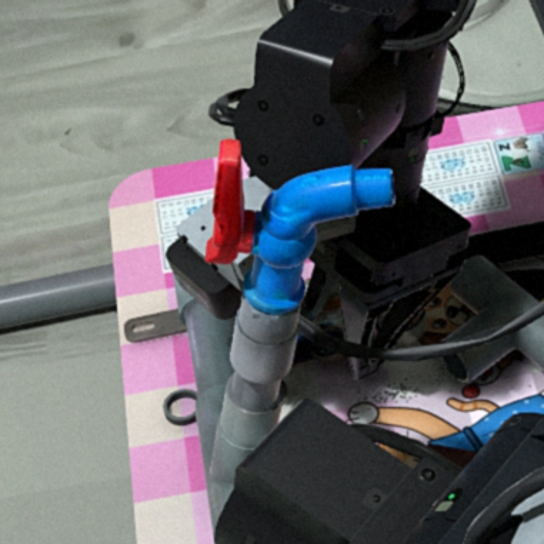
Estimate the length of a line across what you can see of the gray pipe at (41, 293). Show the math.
True size ≈ 3.2 cm
Edges: (38, 278), (47, 319)
Size in pixels = √((47 − 38)² + (319 − 278)²) = 42 px
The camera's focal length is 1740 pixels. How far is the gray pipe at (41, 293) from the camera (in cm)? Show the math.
Depth = focal length × true size ÷ size in pixels = 1740 × 3.2 ÷ 42 = 132.6 cm
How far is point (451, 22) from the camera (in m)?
0.767
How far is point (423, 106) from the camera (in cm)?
81.7
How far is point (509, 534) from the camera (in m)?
0.490
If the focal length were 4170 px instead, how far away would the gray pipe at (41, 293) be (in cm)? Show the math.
Depth = focal length × true size ÷ size in pixels = 4170 × 3.2 ÷ 42 = 317.7 cm
